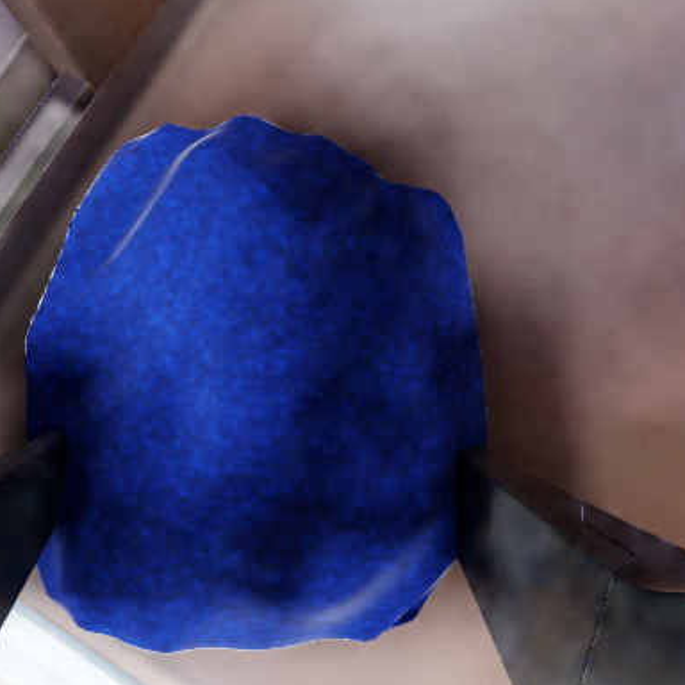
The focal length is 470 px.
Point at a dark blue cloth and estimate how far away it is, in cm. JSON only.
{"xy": [195, 411], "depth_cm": 9.3}
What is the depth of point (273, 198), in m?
0.092
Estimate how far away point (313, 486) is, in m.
0.088
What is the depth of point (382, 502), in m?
0.084
